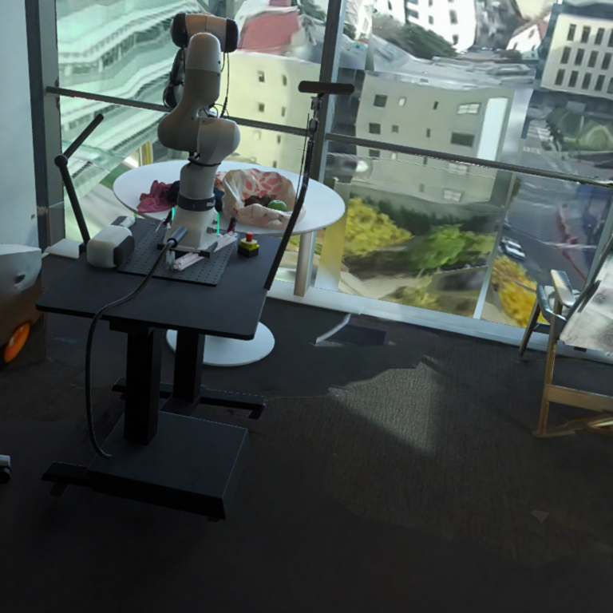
<question>Depth-wise, which is further back, point 16,203 or the stop button at 249,244? Return JSON.</question>
<answer>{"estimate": "point 16,203"}</answer>
<question>Can you measure the white rounded box at 111,242 to the pink cloth at 152,203? Measure in feet. Return JSON.</question>
<answer>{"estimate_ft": 2.3}</answer>
<question>What's the spatial distance between the stop button at 249,244 and point 313,187? Measure in feet. Return JSON.</question>
<answer>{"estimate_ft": 3.4}</answer>
